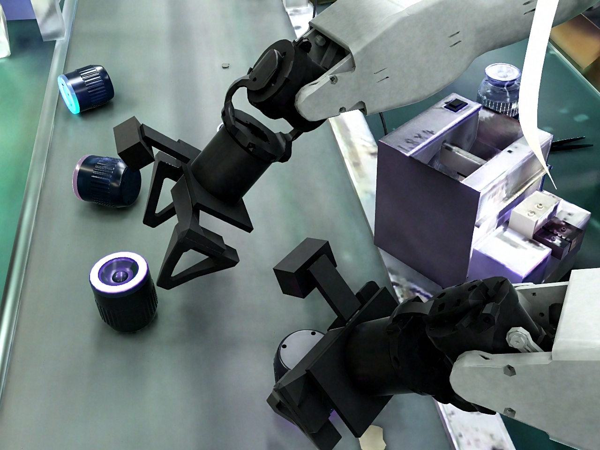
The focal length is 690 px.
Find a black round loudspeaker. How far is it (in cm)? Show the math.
Position in the image: (134, 296)
Edge pixels: (112, 253), (136, 330)
Size in the image = sqrt((136 - 112)^2 + (330 - 253)^2) = 81 px
Physical size ≈ 8.1 cm
Distance from the camera = focal length * physical size / size in the image = 690 * 8.1 / 81 = 69.0 cm
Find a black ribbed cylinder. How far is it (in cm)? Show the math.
Position in the image: (93, 88)
Edge pixels: (80, 68), (93, 108)
Size in the image = sqrt((93 - 80)^2 + (108 - 68)^2) = 42 px
Physical size ≈ 5.9 cm
Distance from the camera = focal length * physical size / size in the image = 690 * 5.9 / 42 = 96.9 cm
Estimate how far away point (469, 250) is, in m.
0.653
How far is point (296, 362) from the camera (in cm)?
58.0
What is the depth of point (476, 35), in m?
0.608
